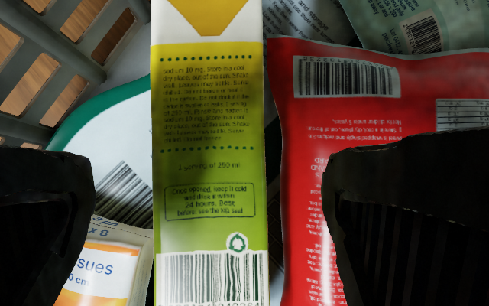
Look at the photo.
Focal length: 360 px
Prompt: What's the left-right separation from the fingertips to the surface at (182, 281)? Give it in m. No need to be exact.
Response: 0.01 left

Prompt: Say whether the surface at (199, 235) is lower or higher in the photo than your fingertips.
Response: lower

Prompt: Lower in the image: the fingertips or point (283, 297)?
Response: point (283, 297)

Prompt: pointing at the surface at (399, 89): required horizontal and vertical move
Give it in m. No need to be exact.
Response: 0.07 right / 0.02 up

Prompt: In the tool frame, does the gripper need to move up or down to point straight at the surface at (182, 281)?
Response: down

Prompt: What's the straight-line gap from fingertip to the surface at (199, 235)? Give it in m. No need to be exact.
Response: 0.03

